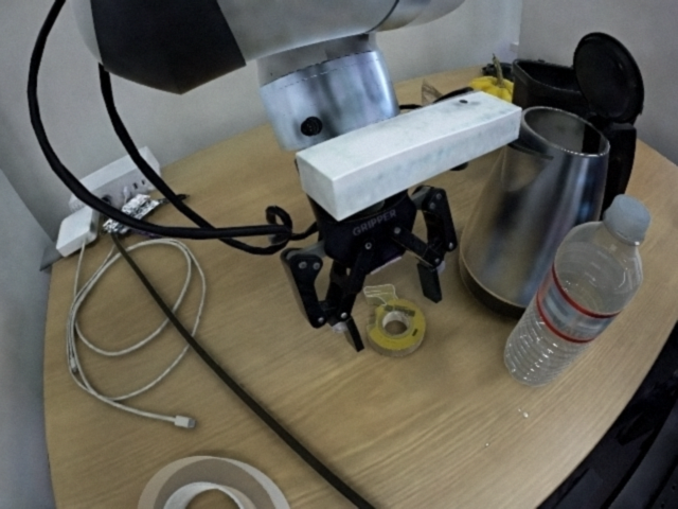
> Distance from the yellow tape roll at <411, 312> to the white translucent tape roll at <174, 491> (centimetres)? Return JSON.
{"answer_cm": 27.0}
> What's the z-distance of the yellow tape roll at <411, 312> from the camera (centimetres)? Return JSON.
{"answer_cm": 32.1}
> Tell me which of the white charger at <86, 220> and the spot at pixel <142, 436> sits nearer to the lens. Return JSON.
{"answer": "spot at pixel <142, 436>"}
> Tell me the distance from the viewpoint to the dark cable at <214, 366>. Use centimetres. Return JSON.
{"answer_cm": 30.5}
> What is the depth separation between the white translucent tape roll at <174, 491> and the white charging cable at <188, 422>, the farther of the two (centimetres)? Return JSON.
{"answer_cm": 6.4}
